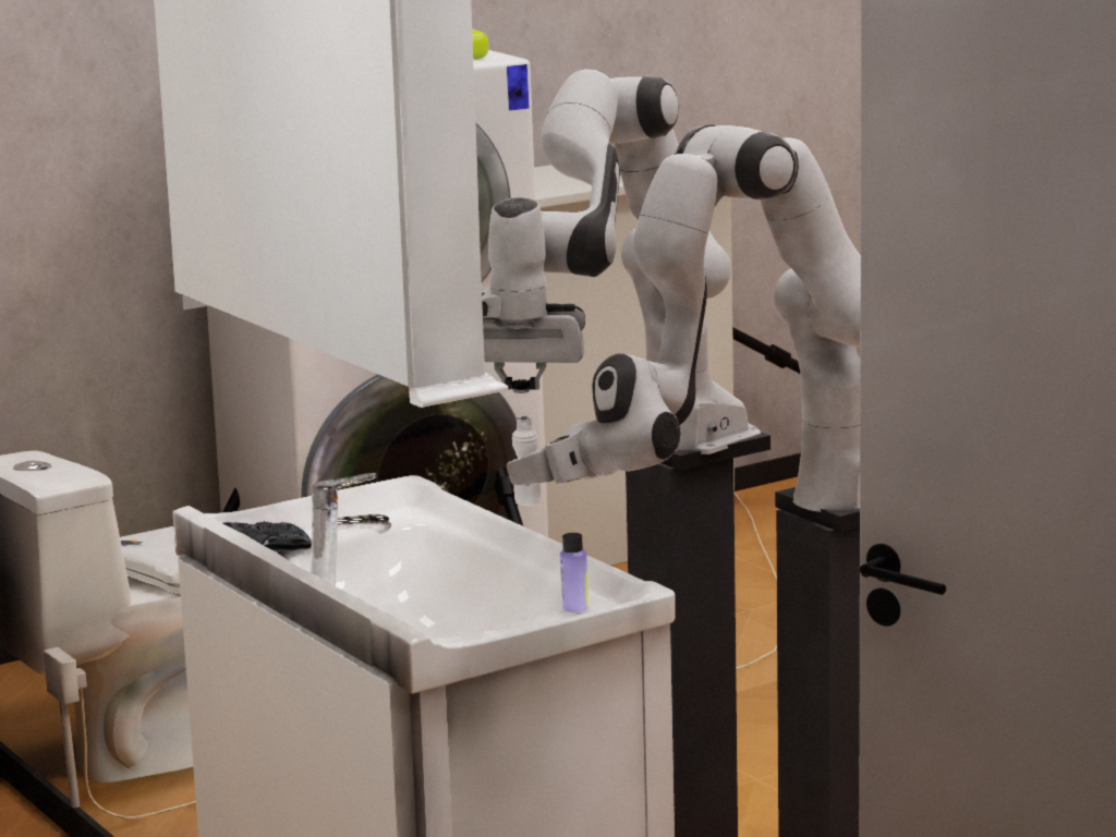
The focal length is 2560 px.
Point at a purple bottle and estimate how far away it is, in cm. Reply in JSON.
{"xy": [571, 597], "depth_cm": 396.9}
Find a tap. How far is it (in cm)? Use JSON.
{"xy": [324, 494], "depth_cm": 399.9}
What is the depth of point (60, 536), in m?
4.972
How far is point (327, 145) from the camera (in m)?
3.605
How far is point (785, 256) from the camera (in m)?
4.103
